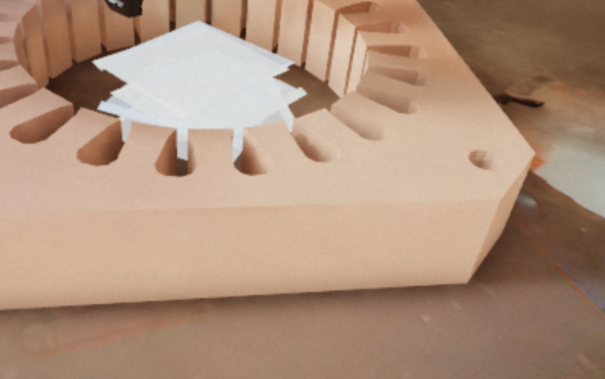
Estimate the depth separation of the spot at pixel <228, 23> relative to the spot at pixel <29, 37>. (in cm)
Roughly 4.0 cm.

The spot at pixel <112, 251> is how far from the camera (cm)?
Roughly 10.6 cm.

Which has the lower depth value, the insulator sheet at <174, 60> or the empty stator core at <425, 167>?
The empty stator core.

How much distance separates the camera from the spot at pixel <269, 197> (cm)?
Roughly 10.7 cm.

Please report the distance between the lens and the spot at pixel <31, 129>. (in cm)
Roughly 11.8 cm.

